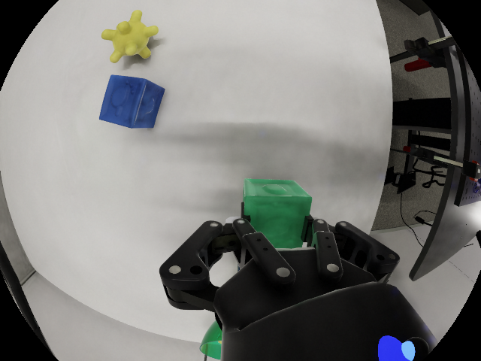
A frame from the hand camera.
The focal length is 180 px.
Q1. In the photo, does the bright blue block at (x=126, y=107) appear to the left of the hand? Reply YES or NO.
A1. YES.

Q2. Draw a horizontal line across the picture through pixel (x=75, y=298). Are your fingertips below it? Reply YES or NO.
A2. NO.

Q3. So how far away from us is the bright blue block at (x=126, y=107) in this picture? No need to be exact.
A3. Around 15 centimetres.

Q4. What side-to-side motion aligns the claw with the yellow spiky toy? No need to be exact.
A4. Left: 16 centimetres.

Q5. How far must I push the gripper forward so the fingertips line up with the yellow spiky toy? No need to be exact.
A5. Around 1 centimetre.

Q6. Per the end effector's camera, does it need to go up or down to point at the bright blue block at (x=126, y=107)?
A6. Up.

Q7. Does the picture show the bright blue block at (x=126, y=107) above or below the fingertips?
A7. The bright blue block at (x=126, y=107) appears above the fingertips in the picture.

